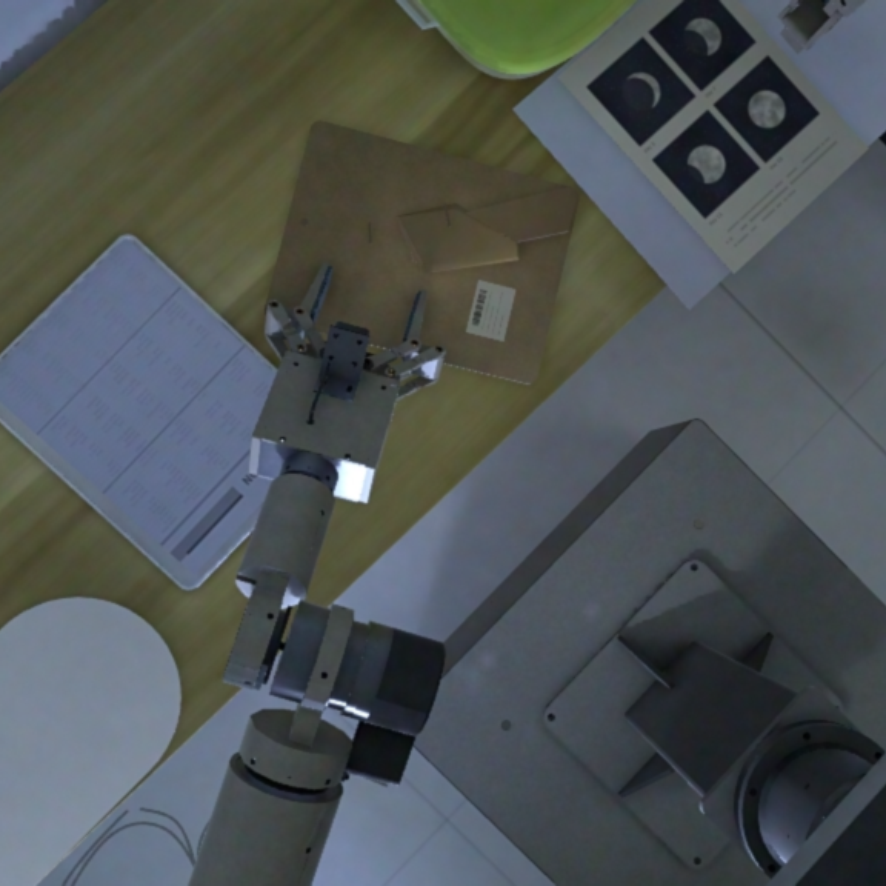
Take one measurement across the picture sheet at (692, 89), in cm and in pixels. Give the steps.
True span ≈ 20.8 cm
Edge pixels: (626, 15), (801, 210)
Span in the image = √((801 − 626)² + (210 − 15)²) = 262 px
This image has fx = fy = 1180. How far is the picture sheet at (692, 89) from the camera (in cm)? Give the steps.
Depth = focal length × true span / span in the image = 1180 × 20.8 / 262 = 93.7 cm
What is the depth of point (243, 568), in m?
0.700
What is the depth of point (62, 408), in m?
0.868
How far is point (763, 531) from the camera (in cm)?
137.3
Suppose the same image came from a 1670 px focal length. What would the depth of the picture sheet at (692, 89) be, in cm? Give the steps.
Depth = focal length × true span / span in the image = 1670 × 20.8 / 262 = 132.6 cm
